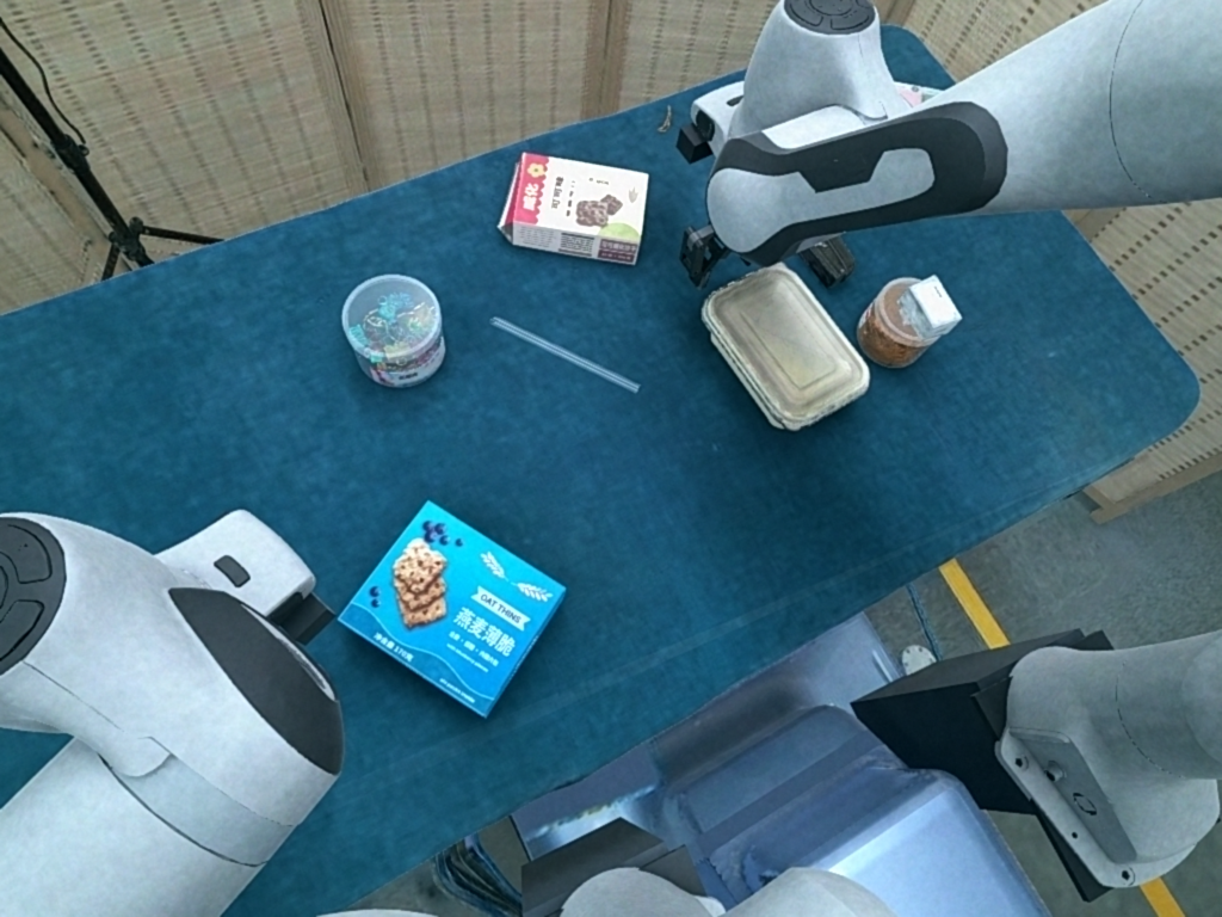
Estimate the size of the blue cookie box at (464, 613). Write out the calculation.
Real size ≈ 16.1 cm
Edges: (383, 560), (527, 654)
Size in the image = √((527 - 383)² + (654 - 560)²) = 172 px
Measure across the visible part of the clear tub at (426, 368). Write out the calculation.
Real size ≈ 8.8 cm
Edges: (362, 370), (444, 352)
Size in the image = √((444 - 362)² + (370 - 352)²) = 84 px
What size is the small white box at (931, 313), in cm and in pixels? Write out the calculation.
Real size ≈ 6.7 cm
Edges: (913, 284), (944, 334)
Size in the image = √((944 - 913)² + (334 - 284)²) = 59 px
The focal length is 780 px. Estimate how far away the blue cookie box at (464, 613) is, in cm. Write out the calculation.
Distance = focal length · real size / size in the image = 780 · 16.1 / 172 = 73.0 cm
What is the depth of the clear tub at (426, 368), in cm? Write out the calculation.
Distance = focal length · real size / size in the image = 780 · 8.8 / 84 = 81.7 cm
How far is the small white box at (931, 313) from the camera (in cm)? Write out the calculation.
Distance = focal length · real size / size in the image = 780 · 6.7 / 59 = 88.6 cm
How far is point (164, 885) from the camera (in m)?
0.294
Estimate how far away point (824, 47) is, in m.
0.577
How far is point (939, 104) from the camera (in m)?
0.444
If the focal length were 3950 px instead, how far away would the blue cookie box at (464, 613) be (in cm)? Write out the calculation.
Distance = focal length · real size / size in the image = 3950 · 16.1 / 172 = 369.7 cm
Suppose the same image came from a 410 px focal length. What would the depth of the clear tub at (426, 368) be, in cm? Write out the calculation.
Distance = focal length · real size / size in the image = 410 · 8.8 / 84 = 43.0 cm
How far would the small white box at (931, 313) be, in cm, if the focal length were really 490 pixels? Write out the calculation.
Distance = focal length · real size / size in the image = 490 · 6.7 / 59 = 55.6 cm
